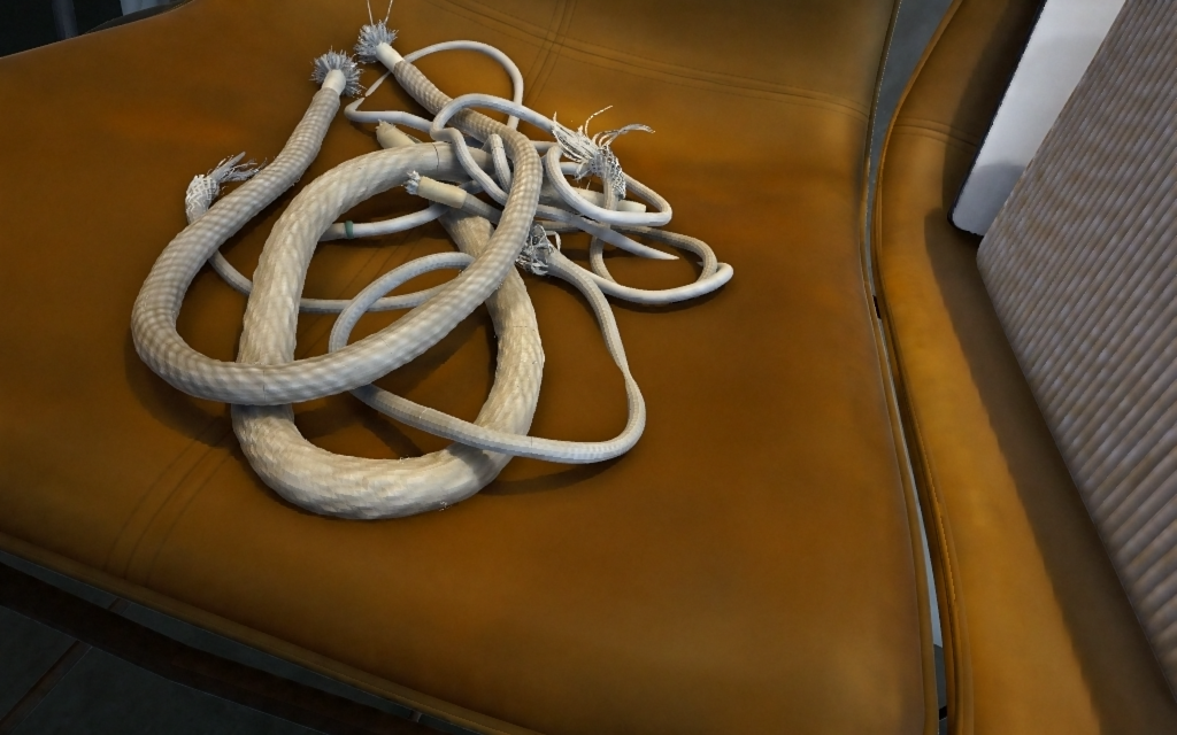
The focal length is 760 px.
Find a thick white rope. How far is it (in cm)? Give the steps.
Pixel: (315, 488)
Edge pixels: (240, 443), (470, 496)
Size in pixels = √((470 − 240)² + (496 − 443)²) = 236 px
Actual size ≈ 7.4 cm
Depth = focal length × actual size / size in pixels = 760 × 7.4 / 236 = 23.8 cm
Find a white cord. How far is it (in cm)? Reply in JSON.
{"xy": [561, 132], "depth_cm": 39.4}
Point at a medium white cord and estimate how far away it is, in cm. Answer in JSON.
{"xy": [412, 412], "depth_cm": 25.2}
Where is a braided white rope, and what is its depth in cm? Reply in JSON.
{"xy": [208, 379], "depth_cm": 23.7}
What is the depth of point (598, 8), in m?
0.498
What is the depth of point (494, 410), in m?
0.259
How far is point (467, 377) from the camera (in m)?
0.296
